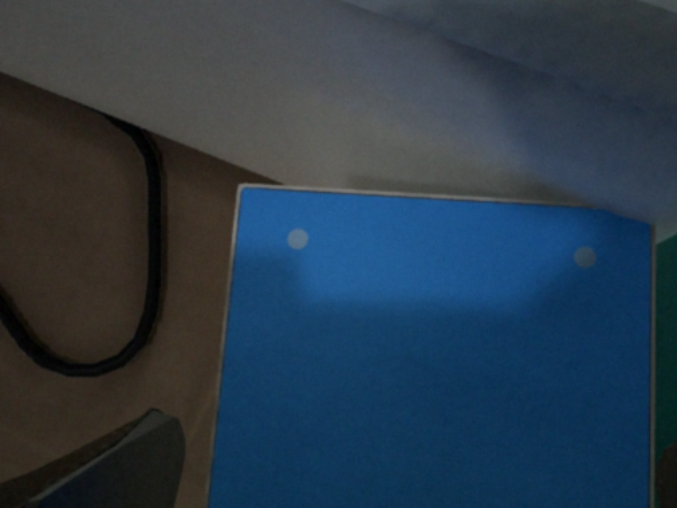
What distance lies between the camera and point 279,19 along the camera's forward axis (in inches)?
4.24

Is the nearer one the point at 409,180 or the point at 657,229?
the point at 657,229

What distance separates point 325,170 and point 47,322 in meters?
0.099

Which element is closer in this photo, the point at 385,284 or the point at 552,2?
the point at 552,2

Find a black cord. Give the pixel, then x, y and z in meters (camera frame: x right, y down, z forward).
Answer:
[35,349], at (-0.084, 0.027, 0.224)

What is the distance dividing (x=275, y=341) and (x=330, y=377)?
11mm

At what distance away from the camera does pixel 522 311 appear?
12.7cm

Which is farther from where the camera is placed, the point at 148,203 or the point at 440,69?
the point at 148,203

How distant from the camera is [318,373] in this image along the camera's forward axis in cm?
12.7

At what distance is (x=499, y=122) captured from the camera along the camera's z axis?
0.365 ft

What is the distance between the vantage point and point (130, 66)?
0.166 meters

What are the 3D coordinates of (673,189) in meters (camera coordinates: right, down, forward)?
(0.045, -0.009, 0.109)

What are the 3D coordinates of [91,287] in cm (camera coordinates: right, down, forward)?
(-7.1, 1.0, 23.1)

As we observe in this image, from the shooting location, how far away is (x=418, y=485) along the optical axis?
4.84 inches

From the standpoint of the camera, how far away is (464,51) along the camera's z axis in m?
0.094

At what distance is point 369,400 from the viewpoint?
0.413 feet

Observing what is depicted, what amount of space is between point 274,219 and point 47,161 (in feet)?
0.436

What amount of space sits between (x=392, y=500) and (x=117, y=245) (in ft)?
0.451
